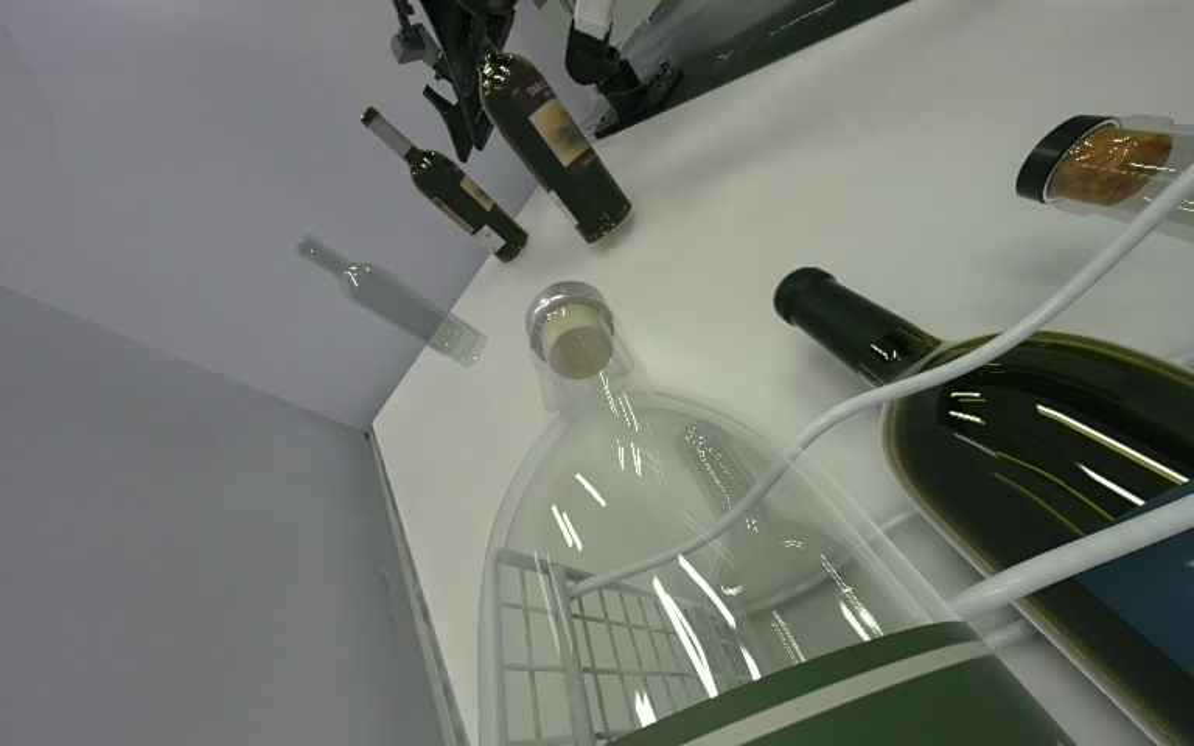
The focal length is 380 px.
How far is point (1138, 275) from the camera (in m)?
0.163
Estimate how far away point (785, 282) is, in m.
0.200
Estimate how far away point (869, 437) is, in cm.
19.7
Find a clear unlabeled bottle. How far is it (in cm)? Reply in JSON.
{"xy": [364, 286], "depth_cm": 48.1}
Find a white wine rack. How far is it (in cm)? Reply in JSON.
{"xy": [1183, 184], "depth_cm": 7.6}
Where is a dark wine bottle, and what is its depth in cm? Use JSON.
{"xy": [540, 108], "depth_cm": 40.6}
